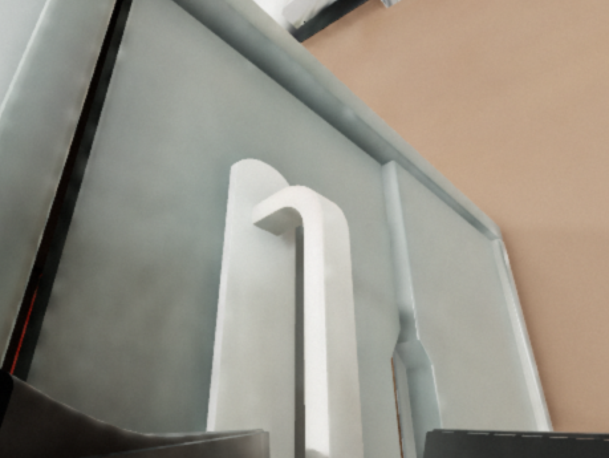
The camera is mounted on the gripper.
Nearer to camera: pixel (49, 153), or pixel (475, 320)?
pixel (49, 153)
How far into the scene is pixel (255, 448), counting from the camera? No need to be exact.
2 inches
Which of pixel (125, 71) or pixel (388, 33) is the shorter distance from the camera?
pixel (125, 71)
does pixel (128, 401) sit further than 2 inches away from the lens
yes
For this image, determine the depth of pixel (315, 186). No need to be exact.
7 inches
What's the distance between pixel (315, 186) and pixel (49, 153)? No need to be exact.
4 inches
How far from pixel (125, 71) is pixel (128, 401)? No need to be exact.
4 inches
